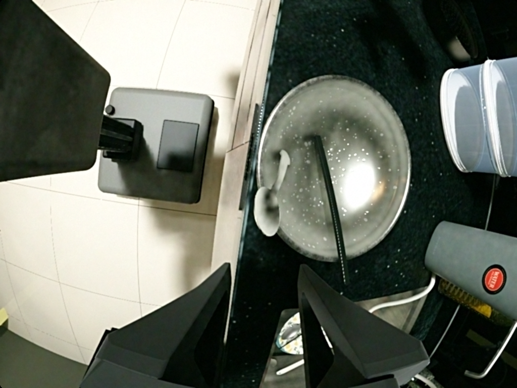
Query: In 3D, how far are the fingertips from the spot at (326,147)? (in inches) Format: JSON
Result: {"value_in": 7.4}
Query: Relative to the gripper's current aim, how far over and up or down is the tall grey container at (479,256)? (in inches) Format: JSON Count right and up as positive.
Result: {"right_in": 14.0, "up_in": -3.9}
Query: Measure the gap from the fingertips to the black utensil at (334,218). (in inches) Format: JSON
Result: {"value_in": 4.9}
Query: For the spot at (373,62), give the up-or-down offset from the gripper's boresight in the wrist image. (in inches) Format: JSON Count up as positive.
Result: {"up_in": 6.5}
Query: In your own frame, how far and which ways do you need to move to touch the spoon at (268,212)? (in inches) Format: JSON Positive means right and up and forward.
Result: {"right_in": 0.1, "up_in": 0.1, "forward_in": 2.6}
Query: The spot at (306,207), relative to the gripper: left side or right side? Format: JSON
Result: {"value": "right"}
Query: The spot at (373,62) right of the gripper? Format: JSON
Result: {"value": true}
